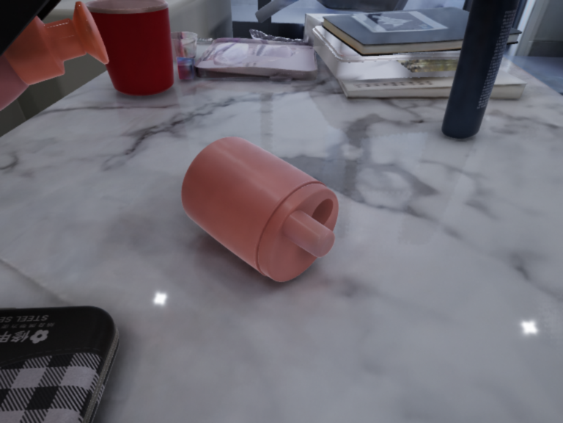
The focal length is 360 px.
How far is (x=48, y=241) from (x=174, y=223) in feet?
0.230

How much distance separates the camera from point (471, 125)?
0.313 metres

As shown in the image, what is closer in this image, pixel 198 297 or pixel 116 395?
pixel 116 395

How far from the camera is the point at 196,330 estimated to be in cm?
16.4

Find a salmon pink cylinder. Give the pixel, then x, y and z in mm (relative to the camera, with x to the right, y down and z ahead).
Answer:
[222, 197], at (-28, -7, 175)

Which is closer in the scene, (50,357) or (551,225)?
(50,357)

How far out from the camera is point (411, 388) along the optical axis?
0.145 metres

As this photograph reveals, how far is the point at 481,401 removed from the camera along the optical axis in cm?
14.1

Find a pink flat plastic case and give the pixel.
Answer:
(249, 53)

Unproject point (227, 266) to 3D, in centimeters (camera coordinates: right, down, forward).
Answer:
(-2.9, 3.0, 19.6)

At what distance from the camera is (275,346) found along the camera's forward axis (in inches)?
6.22

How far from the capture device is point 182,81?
0.440 m

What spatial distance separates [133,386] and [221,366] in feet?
0.113

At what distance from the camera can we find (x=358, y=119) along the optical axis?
35.7 cm

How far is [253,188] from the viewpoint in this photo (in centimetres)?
16.8

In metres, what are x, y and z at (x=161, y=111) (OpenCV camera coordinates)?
(-0.120, -0.101, 0.365)

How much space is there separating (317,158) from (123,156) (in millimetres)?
155

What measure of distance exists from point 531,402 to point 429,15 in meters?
0.481

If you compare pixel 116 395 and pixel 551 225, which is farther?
pixel 551 225
